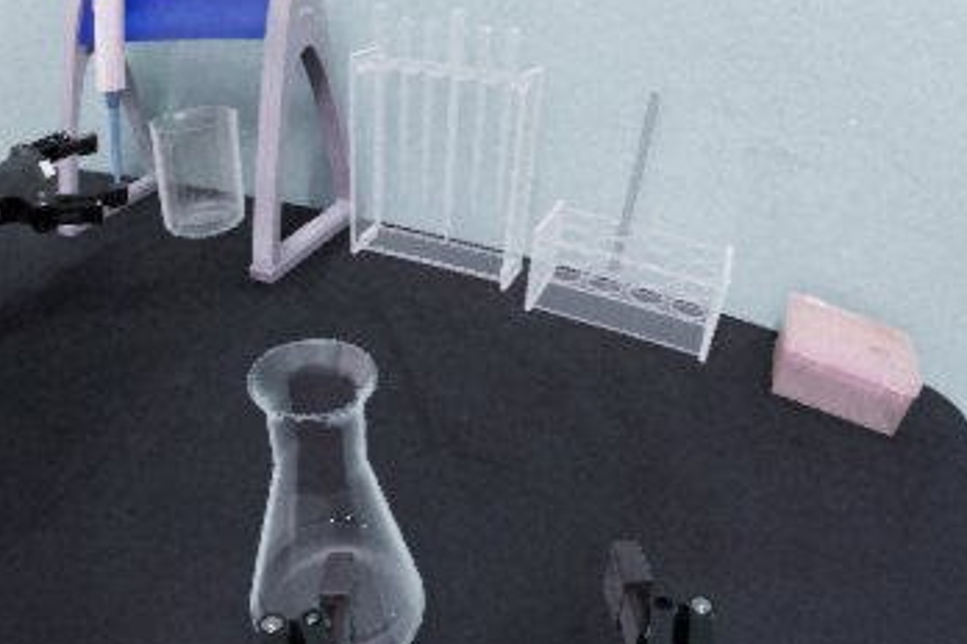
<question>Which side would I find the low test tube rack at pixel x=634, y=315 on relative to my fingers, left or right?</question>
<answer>right</answer>
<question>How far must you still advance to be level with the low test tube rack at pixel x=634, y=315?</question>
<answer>approximately 37.9 centimetres</answer>
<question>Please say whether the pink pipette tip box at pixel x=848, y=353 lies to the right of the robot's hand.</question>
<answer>yes</answer>
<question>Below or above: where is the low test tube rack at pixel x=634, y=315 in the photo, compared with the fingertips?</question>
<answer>above</answer>
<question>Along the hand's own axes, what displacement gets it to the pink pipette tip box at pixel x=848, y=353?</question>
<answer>29.7 centimetres to the right, 3.7 centimetres down, 26.4 centimetres forward</answer>
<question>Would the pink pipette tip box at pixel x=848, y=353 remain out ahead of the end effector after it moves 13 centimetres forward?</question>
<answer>yes</answer>
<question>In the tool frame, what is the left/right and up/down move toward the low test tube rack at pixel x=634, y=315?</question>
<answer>15.6 centimetres to the right, 5.3 centimetres down</answer>
